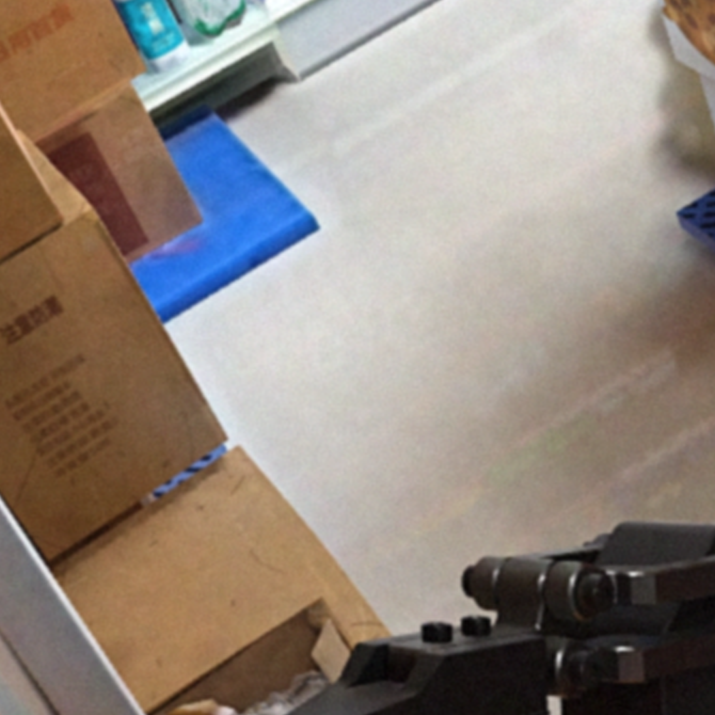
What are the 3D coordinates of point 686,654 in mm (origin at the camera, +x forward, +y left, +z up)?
(281, -58, -52)

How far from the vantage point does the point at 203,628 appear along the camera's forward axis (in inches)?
64.63

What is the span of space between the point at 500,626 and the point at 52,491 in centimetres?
150.0

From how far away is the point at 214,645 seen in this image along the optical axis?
1.618 meters

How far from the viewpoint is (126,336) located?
5.510ft

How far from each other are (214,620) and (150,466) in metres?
0.217

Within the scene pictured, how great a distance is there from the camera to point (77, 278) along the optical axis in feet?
5.314

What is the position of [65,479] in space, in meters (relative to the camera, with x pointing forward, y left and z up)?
(1.728, 0.330, -0.137)

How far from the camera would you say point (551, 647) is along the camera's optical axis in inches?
10.58

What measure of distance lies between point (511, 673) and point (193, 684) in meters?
1.093

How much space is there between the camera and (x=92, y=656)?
0.961m

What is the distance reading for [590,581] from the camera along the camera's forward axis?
0.270m

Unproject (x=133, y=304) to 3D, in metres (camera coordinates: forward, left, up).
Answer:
(1.665, 0.244, 0.058)

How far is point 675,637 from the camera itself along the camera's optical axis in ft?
0.926

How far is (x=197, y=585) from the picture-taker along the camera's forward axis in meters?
1.692
